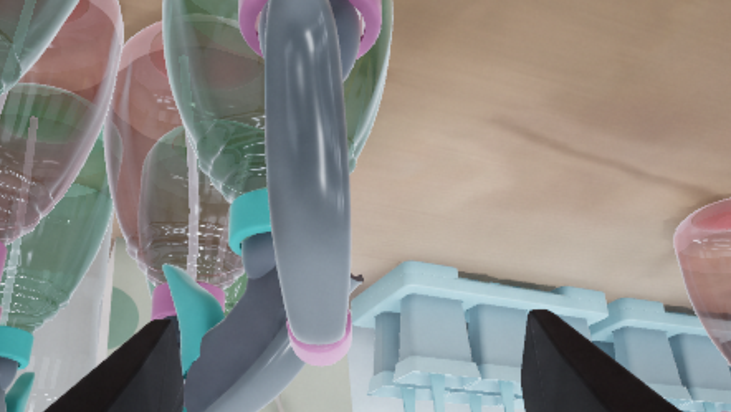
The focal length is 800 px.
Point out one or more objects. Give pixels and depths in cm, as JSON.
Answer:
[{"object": "popsicle mold", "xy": [510, 376], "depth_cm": 63.6}]

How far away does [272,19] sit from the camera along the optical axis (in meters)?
0.12

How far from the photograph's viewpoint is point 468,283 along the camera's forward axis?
2.109 feet

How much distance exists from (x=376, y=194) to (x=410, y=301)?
5.43 inches

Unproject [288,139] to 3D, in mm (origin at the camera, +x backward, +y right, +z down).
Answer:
(-133, -13, -11)

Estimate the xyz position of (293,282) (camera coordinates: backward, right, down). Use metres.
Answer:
(-0.152, -0.014, 0.014)

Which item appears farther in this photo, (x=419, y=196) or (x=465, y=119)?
(x=419, y=196)

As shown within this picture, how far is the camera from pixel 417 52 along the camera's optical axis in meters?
0.39

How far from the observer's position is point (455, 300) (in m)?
0.65

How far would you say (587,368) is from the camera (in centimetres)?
9.1

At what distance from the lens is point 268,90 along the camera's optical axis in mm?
130

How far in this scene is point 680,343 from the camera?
74.8 cm

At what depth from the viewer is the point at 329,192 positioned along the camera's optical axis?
13.8cm

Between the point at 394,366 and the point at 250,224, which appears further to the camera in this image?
the point at 394,366

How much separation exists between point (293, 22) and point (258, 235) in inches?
5.31

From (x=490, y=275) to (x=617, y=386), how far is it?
22.99 inches

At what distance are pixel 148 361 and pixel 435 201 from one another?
44.7 centimetres

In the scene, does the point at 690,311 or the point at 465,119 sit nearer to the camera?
the point at 465,119
